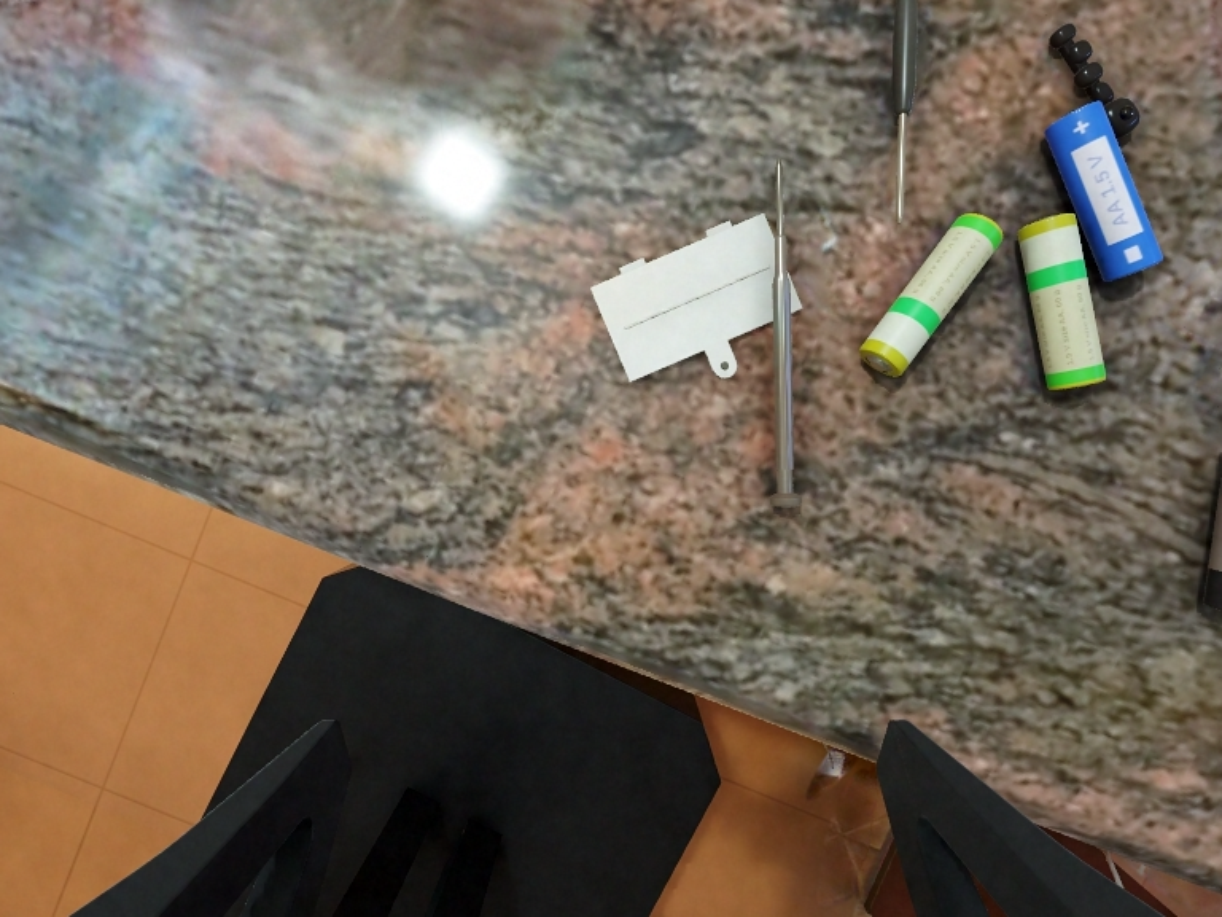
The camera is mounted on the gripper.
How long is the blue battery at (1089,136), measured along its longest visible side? About 49 mm.
